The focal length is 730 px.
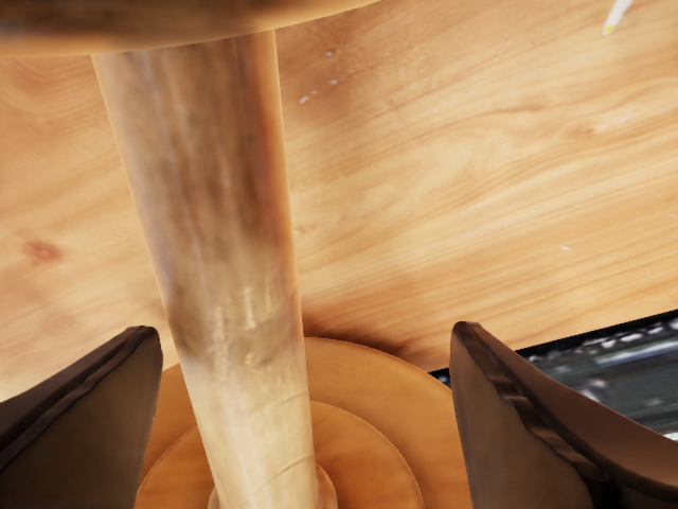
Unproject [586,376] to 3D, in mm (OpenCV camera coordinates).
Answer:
(86, 42, 253)

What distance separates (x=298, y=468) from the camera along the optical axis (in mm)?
172

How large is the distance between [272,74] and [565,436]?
6.4cm

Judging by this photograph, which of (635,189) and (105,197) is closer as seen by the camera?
(635,189)

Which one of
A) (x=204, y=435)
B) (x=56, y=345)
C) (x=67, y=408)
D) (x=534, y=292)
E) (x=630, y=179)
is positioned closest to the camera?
(x=67, y=408)

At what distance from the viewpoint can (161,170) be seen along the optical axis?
108mm

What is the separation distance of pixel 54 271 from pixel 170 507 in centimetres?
10.4

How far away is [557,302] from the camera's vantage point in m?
0.23

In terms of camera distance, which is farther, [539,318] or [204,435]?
[539,318]

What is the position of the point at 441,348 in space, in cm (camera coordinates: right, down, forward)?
(3.6, 3.3, 25.8)

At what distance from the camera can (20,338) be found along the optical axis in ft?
1.01

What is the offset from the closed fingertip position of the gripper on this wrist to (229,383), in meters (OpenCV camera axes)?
(-0.015, 0.013, 0.002)

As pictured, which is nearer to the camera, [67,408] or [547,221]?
[67,408]

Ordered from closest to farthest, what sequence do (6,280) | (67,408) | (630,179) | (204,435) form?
(67,408)
(204,435)
(630,179)
(6,280)

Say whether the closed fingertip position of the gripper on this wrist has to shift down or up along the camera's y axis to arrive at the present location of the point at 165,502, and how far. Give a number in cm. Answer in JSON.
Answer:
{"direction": "down", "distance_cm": 5.9}

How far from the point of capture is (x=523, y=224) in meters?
0.21

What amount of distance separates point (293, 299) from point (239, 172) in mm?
36

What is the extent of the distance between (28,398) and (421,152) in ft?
0.41

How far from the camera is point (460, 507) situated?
8.40 inches

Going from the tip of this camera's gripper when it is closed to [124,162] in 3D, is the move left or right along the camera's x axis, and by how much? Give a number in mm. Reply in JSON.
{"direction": "left", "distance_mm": 27}

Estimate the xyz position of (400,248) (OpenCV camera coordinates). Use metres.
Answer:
(0.019, -0.002, 0.225)

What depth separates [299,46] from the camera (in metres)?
0.18

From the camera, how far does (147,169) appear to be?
0.11m

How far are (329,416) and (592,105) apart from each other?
0.12 m

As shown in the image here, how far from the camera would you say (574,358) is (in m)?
0.25

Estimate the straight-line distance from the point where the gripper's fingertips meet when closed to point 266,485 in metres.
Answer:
0.05

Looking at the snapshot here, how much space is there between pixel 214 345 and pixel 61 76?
0.11 m
